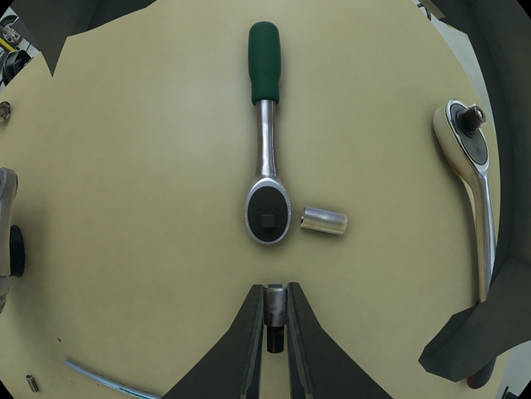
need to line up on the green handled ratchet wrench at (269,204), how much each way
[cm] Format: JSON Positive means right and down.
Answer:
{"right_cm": -0.3, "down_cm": -2.9}
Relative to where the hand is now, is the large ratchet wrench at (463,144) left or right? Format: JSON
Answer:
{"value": "right"}
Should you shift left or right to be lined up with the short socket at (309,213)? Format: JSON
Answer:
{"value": "right"}
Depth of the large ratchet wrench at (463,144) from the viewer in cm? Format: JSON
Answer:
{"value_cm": 10.3}
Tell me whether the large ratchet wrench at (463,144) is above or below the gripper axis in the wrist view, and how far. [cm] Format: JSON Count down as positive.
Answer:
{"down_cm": -6.8}
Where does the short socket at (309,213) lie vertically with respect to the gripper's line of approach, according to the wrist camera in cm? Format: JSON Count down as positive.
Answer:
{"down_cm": -2.4}
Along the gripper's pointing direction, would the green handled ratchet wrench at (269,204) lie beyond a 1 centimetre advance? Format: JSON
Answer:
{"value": true}
